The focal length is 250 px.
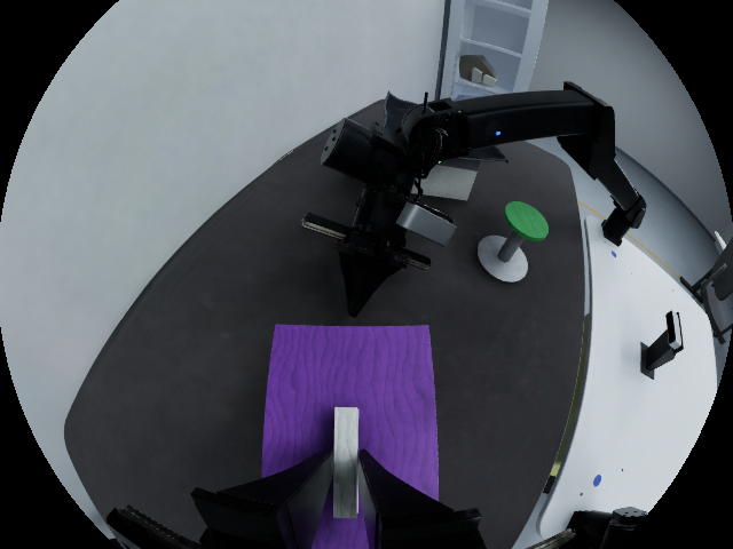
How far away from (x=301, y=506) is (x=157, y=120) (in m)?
0.491

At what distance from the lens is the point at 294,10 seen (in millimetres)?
321

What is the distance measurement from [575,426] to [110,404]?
2.371ft

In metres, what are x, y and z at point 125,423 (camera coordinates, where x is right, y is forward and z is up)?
(-0.379, 0.220, -0.235)

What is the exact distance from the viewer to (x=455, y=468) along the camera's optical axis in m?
0.224

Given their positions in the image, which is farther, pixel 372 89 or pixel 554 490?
pixel 372 89

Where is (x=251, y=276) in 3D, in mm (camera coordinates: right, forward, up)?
(-179, 370, -3)

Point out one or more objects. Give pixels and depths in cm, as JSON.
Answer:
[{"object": "stand", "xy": [505, 270], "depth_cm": 36.3}]

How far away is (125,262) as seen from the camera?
0.308 m

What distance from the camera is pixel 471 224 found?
42.9cm

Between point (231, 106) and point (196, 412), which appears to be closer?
point (196, 412)

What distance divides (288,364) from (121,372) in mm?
393

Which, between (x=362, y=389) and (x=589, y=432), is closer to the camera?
(x=362, y=389)

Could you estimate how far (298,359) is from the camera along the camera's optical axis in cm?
15.7

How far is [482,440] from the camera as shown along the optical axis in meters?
0.239

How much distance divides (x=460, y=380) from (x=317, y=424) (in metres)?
0.215

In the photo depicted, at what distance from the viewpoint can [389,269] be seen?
0.281 m

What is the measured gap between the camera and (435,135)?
0.222 m
